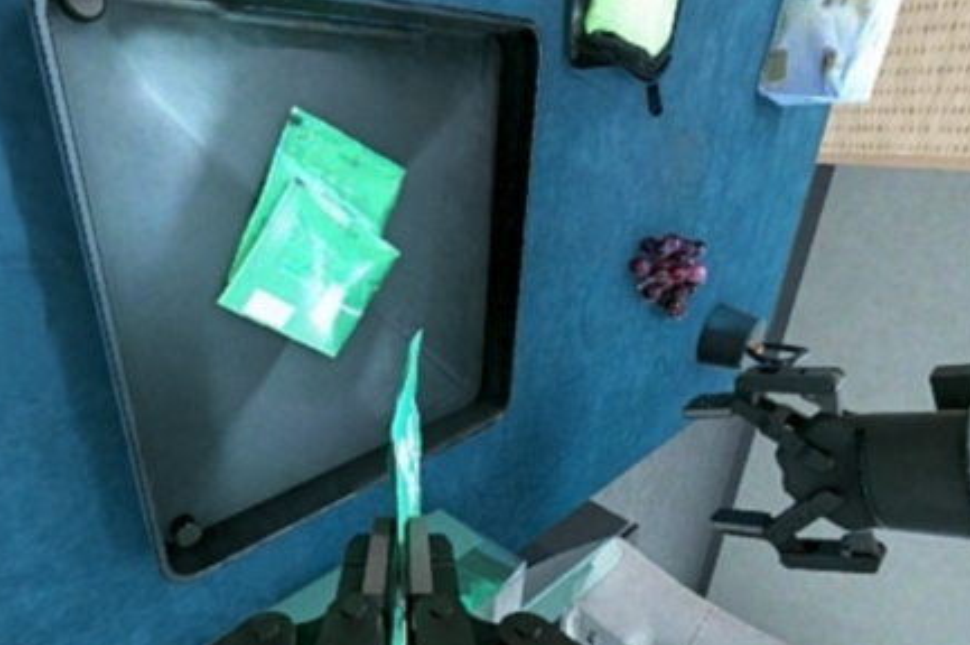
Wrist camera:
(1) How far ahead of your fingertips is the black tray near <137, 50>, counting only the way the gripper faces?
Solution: About 10.9cm
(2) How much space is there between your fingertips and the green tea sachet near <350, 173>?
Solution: About 21.9cm
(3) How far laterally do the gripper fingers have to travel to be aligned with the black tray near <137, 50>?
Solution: Left: 10.7cm
